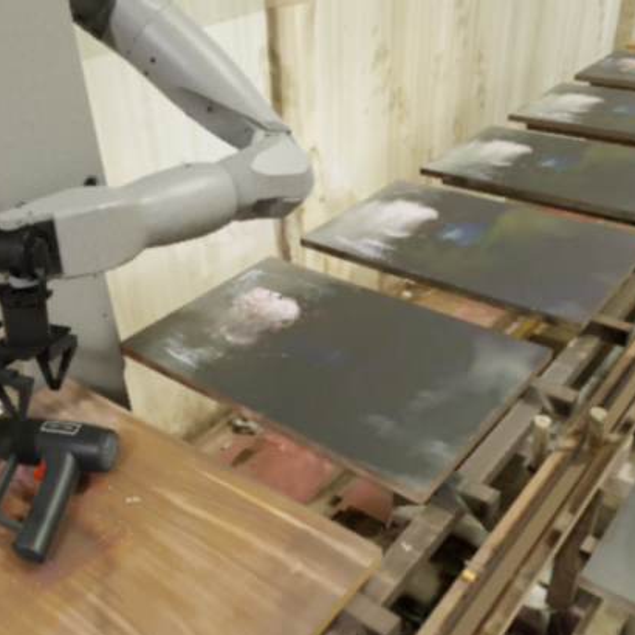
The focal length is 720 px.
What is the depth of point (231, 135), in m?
1.141
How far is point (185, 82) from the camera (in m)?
1.077
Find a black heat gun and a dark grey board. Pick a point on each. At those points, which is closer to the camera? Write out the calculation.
Black heat gun: pixel (11, 443), depth ≈ 98.0 cm
Dark grey board: pixel (431, 234), depth ≈ 154.8 cm
Compare the depths: 98.0 < 154.8
Answer: black heat gun
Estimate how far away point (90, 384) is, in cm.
127.8
